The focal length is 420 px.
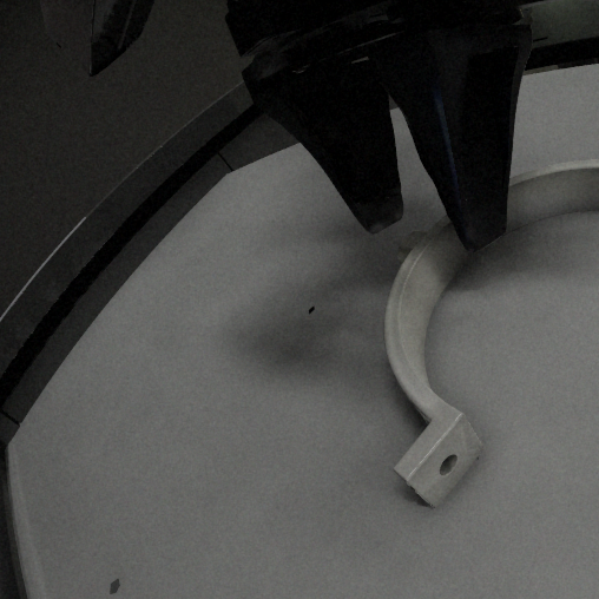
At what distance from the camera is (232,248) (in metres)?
0.34

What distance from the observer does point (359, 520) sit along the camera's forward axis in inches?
4.22

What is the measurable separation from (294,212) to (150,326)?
149 mm

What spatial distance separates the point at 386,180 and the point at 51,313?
0.48m

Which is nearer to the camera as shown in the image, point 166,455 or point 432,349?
point 432,349

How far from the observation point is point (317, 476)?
0.13 metres

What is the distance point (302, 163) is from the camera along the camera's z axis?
409 mm

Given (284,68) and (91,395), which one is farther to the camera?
(91,395)

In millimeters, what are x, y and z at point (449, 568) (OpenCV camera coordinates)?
(36, 65, 82)

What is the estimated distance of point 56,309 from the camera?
48.5 cm

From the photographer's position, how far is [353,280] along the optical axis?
19.9 centimetres

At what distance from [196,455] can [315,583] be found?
0.09 meters

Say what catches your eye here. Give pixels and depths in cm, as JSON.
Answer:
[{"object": "white pipe clamp", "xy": [423, 271], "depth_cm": 14.7}]

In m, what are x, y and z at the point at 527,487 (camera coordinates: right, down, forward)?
(0.056, 0.046, 0.085)

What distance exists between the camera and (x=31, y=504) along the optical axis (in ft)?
0.84

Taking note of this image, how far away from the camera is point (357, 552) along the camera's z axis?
3.93 inches

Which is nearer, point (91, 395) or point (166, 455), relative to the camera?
point (166, 455)
